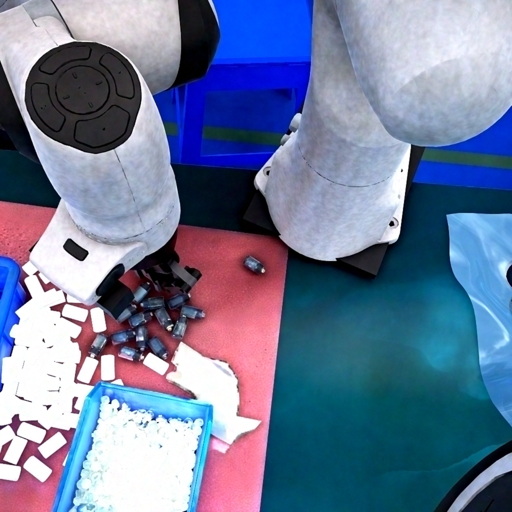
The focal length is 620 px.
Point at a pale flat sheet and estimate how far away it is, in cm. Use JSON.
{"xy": [190, 363], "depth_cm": 66.3}
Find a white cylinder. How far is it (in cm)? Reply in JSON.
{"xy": [66, 310], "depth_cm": 66.6}
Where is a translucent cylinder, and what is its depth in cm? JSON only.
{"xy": [99, 342], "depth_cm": 65.7}
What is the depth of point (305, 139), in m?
0.593
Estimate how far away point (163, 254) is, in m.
0.557
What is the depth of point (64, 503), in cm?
56.3
